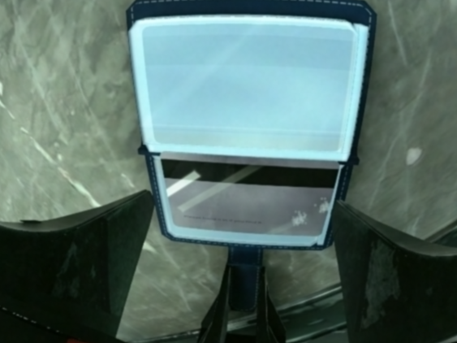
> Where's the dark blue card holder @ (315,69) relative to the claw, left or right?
right
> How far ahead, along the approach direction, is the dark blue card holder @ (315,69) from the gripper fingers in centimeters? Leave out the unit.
1.7
